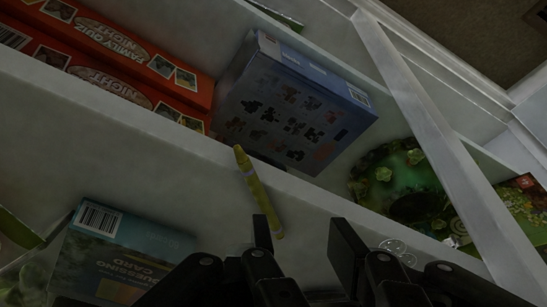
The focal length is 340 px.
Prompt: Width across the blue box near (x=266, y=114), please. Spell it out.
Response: two hundred five millimetres

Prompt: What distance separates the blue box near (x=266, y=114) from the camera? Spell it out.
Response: four hundred fifty-three millimetres

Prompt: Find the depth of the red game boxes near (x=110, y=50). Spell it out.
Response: three hundred ninety-eight millimetres

